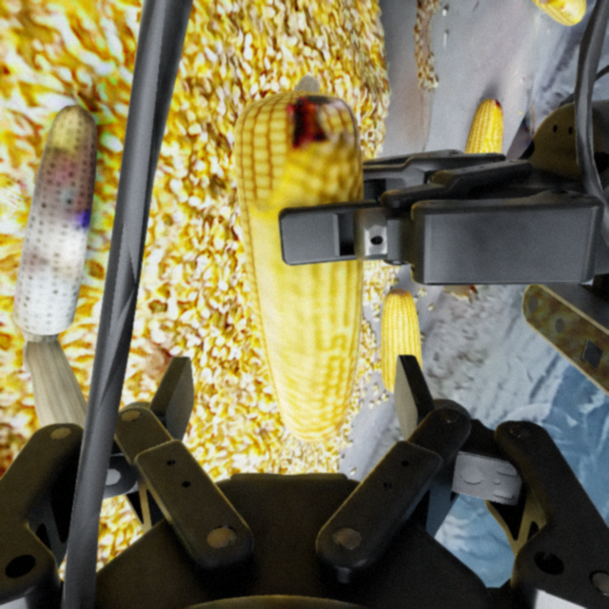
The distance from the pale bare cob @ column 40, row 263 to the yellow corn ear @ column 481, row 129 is 0.650 metres.
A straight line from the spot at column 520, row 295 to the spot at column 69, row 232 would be 0.654 metres long.
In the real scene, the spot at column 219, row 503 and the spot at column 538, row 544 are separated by 0.068 metres, point to point.
